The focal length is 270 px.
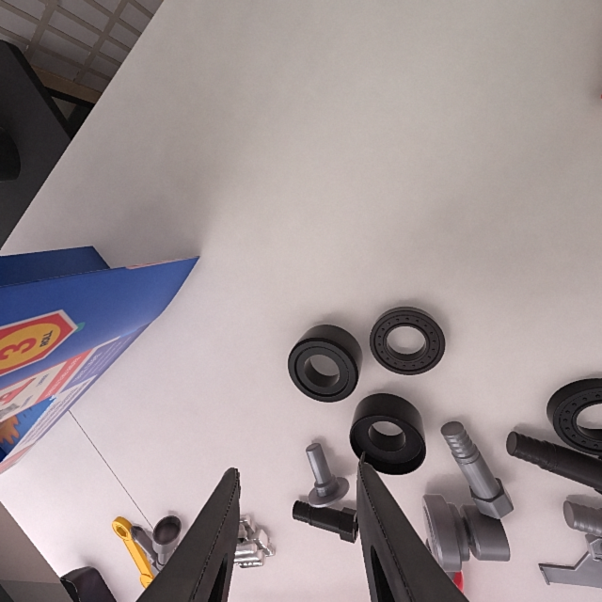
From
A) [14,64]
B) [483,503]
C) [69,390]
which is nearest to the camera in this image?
[483,503]

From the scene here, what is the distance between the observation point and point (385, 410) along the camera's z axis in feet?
0.539

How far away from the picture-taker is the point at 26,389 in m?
0.173

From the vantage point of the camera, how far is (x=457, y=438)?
16.1 cm

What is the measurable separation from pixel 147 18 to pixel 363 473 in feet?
3.562

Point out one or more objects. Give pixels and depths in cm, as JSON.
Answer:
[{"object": "black ring", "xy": [425, 354], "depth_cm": 15.7}, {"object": "black tire", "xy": [403, 415], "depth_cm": 16.2}]

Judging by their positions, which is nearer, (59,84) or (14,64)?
(14,64)

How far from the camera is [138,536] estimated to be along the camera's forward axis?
34.5 centimetres

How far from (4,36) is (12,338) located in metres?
0.917

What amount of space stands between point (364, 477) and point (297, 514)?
193 millimetres

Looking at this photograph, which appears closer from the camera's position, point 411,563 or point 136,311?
point 411,563

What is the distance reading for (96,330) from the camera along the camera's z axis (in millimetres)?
168

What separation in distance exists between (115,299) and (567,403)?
249mm

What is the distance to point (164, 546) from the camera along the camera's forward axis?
0.961 feet

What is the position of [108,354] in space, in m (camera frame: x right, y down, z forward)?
(-0.161, 0.045, 0.230)

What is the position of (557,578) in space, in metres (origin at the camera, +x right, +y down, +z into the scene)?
(0.166, 0.181, 0.178)

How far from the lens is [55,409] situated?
27.7 cm

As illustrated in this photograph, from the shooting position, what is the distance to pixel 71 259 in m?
0.212
